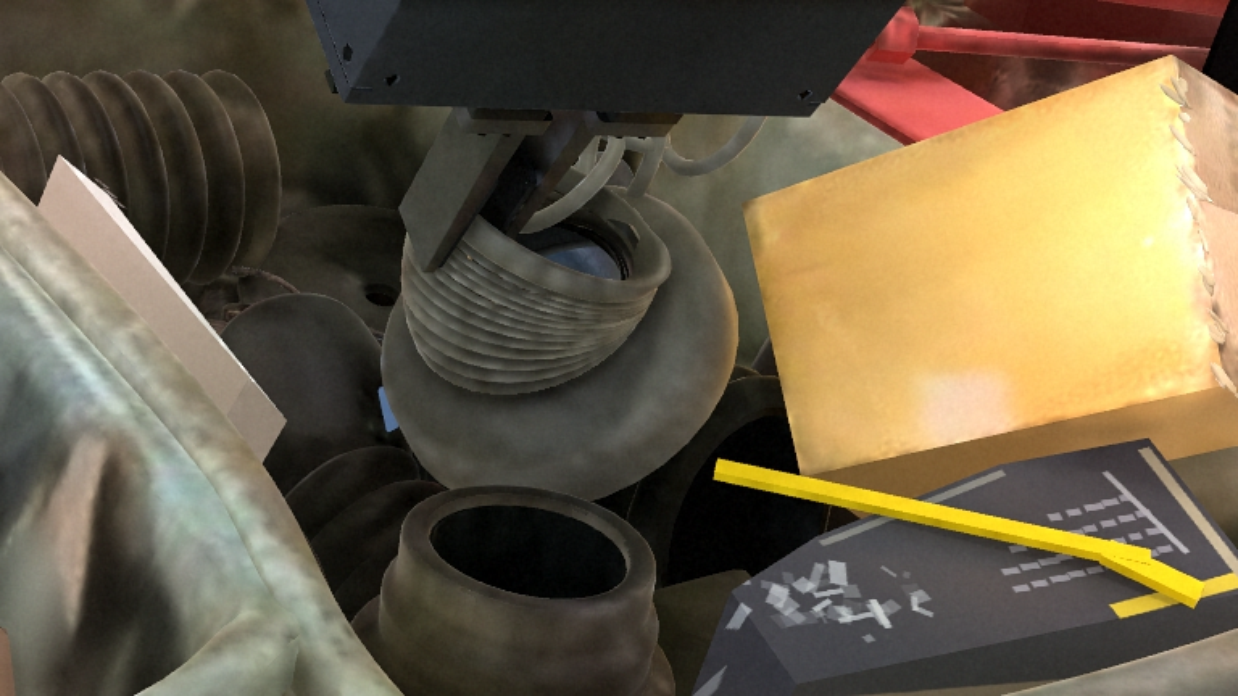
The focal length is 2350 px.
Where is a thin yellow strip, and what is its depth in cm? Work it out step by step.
Location: (943, 516)
Opposite edges: (738, 462), (1203, 587)
Size in the image = sqrt((1203 - 738)^2 + (587 - 462)^2) = 482 px
Physical size ≈ 14.3 cm
Distance = focal length * physical size / size in the image = 2350 * 14.3 / 482 = 69.7 cm
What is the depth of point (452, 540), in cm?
69.6
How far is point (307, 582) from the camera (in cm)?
58.0
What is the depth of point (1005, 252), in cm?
76.1
